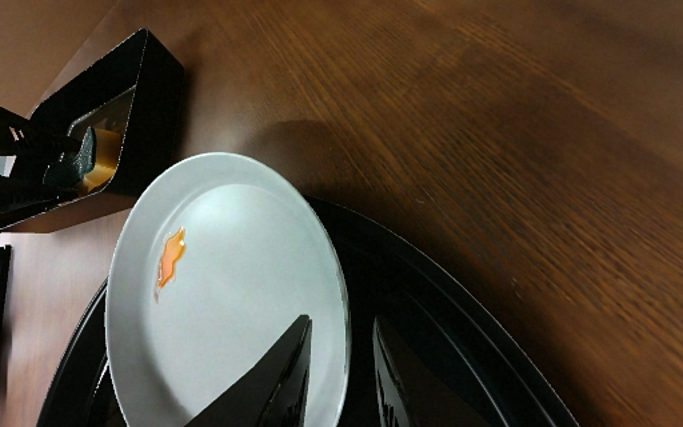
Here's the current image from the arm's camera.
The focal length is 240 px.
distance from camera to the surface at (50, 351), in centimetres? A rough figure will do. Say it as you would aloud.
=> twenty-five centimetres
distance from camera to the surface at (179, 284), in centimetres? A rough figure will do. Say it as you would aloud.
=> seventeen centimetres
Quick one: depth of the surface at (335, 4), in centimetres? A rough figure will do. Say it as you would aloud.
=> twenty centimetres
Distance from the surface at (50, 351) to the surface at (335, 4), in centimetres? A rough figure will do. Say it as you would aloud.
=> forty-five centimetres
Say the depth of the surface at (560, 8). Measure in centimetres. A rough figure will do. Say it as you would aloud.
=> thirteen centimetres
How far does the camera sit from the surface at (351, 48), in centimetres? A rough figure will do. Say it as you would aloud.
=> eighteen centimetres
